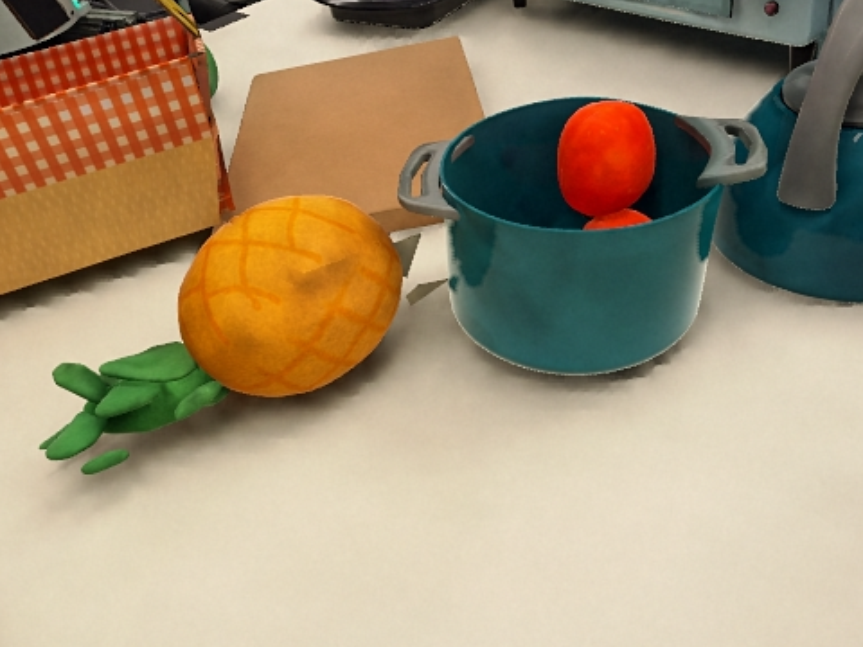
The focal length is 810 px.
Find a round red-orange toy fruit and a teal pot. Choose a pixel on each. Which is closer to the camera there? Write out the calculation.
Round red-orange toy fruit: pixel (612, 173), depth ≈ 34.1 cm
Teal pot: pixel (502, 223), depth ≈ 30.6 cm
Comparison: 30.6 < 34.1
Closer: teal pot
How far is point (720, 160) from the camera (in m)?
0.313
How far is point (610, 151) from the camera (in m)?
0.339
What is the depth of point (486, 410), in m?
0.346
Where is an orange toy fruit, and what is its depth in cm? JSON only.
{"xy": [281, 272], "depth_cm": 32.5}
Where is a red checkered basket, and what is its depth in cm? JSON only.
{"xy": [60, 157], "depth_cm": 42.4}
